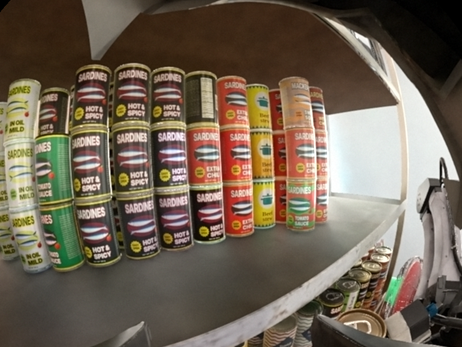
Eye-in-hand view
Query: TCP to the black sardine can at 138,79, side/vertical/depth components?
Result: Your fingertips get to the black sardine can at 138,79 if you move the hand 11.4 centimeters to the left, 20.0 centimeters up and 15.7 centimeters forward.
Query: TCP to the grey orange fish can at 291,99, side/vertical/depth components?
Result: Your fingertips get to the grey orange fish can at 291,99 if you move the hand 10.8 centimeters to the right, 19.8 centimeters up and 23.1 centimeters forward.
Query: TCP to the green sardine can at 59,188, side/vertical/depth components?
Result: Your fingertips get to the green sardine can at 59,188 if you move the hand 20.1 centimeters to the left, 6.2 centimeters up and 11.3 centimeters forward.
Query: TCP to the red green sardine can at 298,200, side/vertical/depth components?
Result: Your fingertips get to the red green sardine can at 298,200 if you move the hand 12.0 centimeters to the right, 3.1 centimeters up and 23.6 centimeters forward.
Query: TCP to the spot at 103,229, side/vertical/depth components?
Result: Your fingertips get to the spot at 103,229 if you move the hand 15.4 centimeters to the left, 0.7 centimeters up and 13.9 centimeters forward.
Query: What distance along the pointing axis separates the jaws from the spot at 82,297?
Result: The approach depth from the fingertips to the spot at 82,297 is about 6.3 centimeters.
Query: Tell me how far into the scene the spot at 258,312 sits, measured from the camera.
Result: The z-distance from the camera to the spot at 258,312 is 11.8 centimeters.
